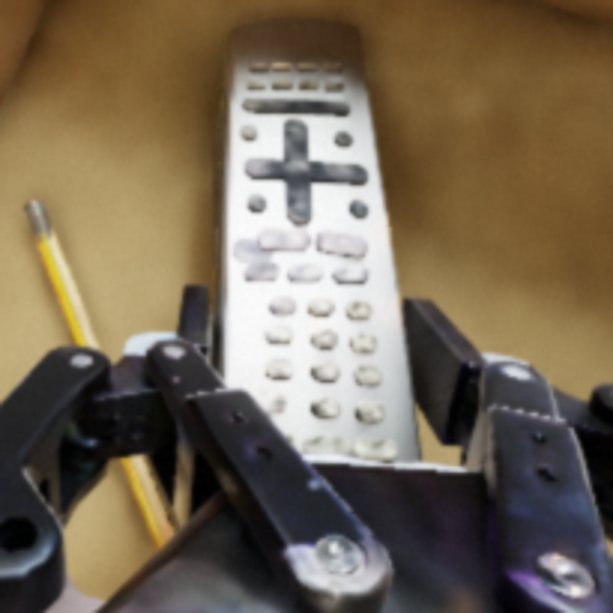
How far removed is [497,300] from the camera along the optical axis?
0.802 ft

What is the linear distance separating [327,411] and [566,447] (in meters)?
0.055

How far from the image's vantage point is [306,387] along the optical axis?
0.150 meters

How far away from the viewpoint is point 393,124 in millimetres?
238

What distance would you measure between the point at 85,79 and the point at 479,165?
0.162m

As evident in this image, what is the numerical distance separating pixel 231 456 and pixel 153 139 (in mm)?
171

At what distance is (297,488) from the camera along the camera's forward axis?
0.267 ft

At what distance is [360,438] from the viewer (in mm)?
148

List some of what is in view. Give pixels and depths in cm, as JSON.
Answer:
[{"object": "yellow pencil", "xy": [40, 231], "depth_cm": 20.5}]

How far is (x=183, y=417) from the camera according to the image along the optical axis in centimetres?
9.8

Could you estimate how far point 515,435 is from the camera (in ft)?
0.342

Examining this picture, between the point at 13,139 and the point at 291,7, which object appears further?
the point at 291,7

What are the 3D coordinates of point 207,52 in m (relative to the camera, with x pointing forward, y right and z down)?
(0.225, -0.043, -0.106)

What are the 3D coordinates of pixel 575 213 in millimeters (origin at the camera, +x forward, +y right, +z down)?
(250, 94, -38)

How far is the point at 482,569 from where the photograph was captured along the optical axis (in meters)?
0.084

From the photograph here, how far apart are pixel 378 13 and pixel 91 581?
251 millimetres
